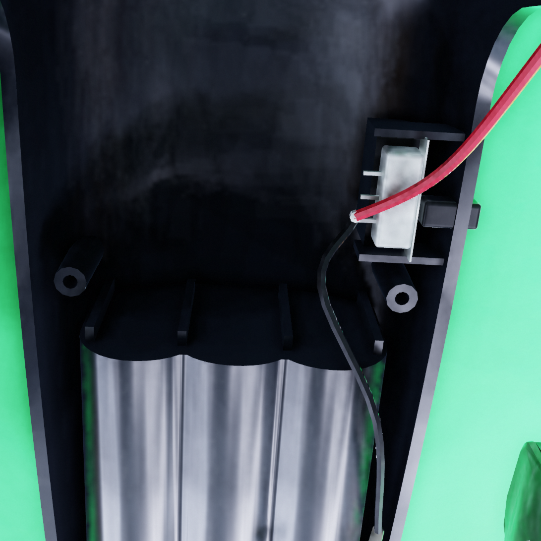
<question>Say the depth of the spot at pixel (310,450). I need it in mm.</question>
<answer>about 102 mm</answer>
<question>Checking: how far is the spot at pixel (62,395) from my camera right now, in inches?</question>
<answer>about 4.4 in</answer>
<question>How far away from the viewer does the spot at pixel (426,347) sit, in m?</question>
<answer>about 0.105 m</answer>
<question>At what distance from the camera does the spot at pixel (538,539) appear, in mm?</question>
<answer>about 85 mm</answer>
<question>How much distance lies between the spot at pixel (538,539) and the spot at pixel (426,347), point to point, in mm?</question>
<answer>about 29 mm</answer>
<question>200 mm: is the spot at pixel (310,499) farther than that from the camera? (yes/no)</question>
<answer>no</answer>
